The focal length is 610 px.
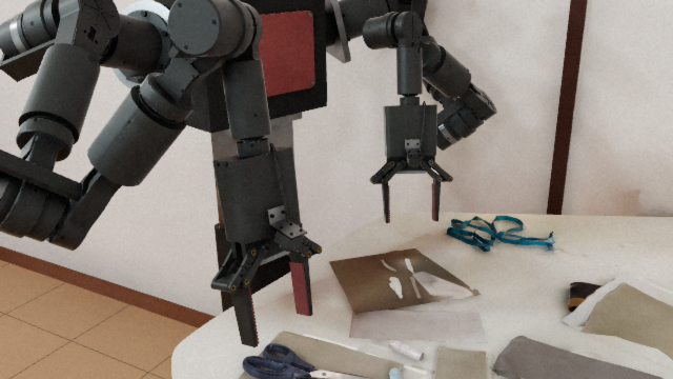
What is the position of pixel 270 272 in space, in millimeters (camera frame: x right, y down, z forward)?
(-151, 189, 1408)

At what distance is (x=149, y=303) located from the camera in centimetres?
251.2

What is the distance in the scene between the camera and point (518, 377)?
2.855 feet

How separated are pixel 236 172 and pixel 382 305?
496mm

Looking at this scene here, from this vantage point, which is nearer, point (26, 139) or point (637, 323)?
point (26, 139)

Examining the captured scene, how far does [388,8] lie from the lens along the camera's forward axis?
144.4cm

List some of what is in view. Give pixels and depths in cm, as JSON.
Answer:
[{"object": "long pale pink sheet", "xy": [375, 326], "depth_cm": 101.2}, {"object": "teal tape", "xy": [549, 241], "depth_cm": 127.9}, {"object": "beige fabric", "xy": [645, 327], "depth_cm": 98.8}]

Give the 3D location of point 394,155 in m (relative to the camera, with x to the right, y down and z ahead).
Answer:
(0.107, -0.063, 1.126)

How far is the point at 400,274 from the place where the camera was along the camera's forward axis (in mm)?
1172

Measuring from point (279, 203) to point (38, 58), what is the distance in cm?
47.0

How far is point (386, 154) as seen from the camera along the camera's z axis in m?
1.137

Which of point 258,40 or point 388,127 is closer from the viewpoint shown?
point 258,40

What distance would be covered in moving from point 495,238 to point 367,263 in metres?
0.292

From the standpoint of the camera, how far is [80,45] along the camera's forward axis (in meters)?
0.850

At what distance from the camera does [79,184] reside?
0.740 meters

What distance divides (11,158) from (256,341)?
0.345m

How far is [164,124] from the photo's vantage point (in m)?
0.675

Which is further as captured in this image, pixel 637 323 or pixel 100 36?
pixel 637 323
